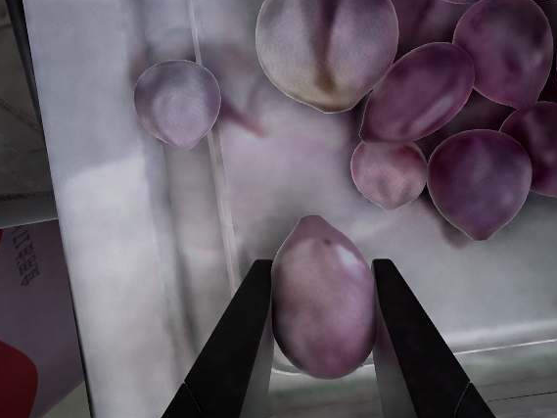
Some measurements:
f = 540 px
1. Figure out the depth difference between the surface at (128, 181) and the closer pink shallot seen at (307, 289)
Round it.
5 centimetres
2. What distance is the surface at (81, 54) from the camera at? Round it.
15 centimetres
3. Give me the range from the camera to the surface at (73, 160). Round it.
15 centimetres
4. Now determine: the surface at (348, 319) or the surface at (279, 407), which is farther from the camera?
the surface at (279, 407)
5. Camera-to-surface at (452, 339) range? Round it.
15 centimetres
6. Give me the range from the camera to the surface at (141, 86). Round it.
14 centimetres
